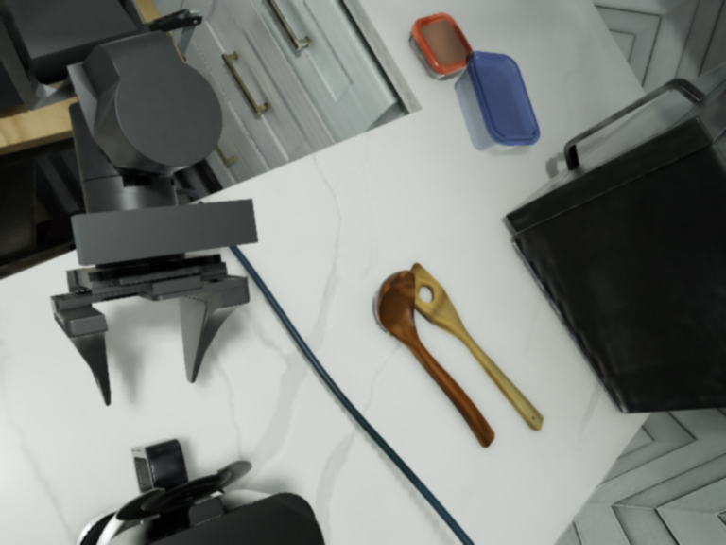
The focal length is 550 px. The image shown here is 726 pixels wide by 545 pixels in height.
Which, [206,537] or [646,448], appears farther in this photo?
[646,448]

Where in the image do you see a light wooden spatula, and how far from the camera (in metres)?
[444, 308], 0.776 metres

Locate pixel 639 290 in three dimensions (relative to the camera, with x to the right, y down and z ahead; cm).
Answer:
(38.1, 2.4, 75.7)

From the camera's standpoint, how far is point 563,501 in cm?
79.5

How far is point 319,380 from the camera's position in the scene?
0.662 m

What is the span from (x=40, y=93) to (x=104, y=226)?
0.112 m

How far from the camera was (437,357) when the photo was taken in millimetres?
756

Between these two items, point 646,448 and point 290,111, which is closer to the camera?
point 646,448

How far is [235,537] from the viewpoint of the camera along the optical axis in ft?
1.096

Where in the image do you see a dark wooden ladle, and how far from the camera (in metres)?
(396, 317), 0.733 metres

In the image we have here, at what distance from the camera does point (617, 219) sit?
0.728m

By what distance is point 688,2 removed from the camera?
1100 mm

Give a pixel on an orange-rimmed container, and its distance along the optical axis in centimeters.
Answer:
[439,45], 88.6 centimeters

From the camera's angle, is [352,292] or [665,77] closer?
[352,292]

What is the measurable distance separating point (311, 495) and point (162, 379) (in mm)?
211

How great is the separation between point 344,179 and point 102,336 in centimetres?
47.8

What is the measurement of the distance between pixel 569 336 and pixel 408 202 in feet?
1.151

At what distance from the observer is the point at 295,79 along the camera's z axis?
1086mm

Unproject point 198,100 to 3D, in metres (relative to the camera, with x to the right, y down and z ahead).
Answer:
(-0.089, -0.094, 0.300)

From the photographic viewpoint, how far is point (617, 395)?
0.875 metres
